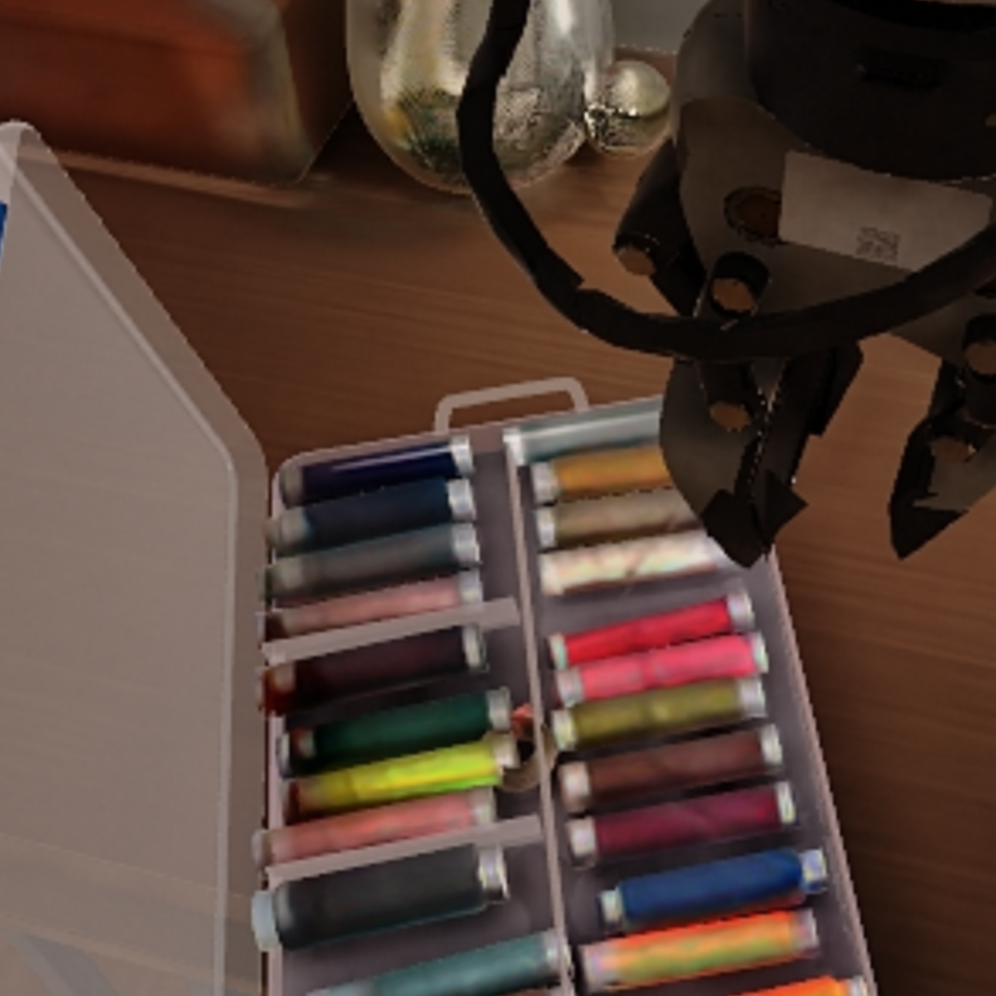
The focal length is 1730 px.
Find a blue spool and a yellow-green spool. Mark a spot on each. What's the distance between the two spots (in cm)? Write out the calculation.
Blue spool: at (691, 899), depth ≈ 45.5 cm
Yellow-green spool: at (355, 783), depth ≈ 48.5 cm
Difference across the image ≈ 9.8 cm
Depth difference = 48.5 - 45.5 = 3.0 cm
Total distance = sqrt(difference across the image^2 + depth difference^2) = sqrt(9.8^2 + 3.0^2) = 10.2 cm
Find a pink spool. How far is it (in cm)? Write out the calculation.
Location: (593, 681)
Opposite edges: (551, 688), (764, 650)
Span in the image = sqrt((764 - 551)^2 + (688 - 650)^2) = 216 px
Physical span ≈ 6.3 cm
Depth = focal length * physical span / span in the image = 1730 * 6.3 / 216 = 50.5 cm
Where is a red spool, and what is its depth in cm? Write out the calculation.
Location: (654, 633)
Opposite edges: (547, 656), (750, 608)
Span in the image = sqrt((750 - 547)^2 + (656 - 608)^2) = 209 px
Physical span ≈ 6.2 cm
Depth = focal length * physical span / span in the image = 1730 * 6.2 / 209 = 51.3 cm
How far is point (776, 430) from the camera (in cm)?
33.8
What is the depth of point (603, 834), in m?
0.47
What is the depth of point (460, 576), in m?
0.53
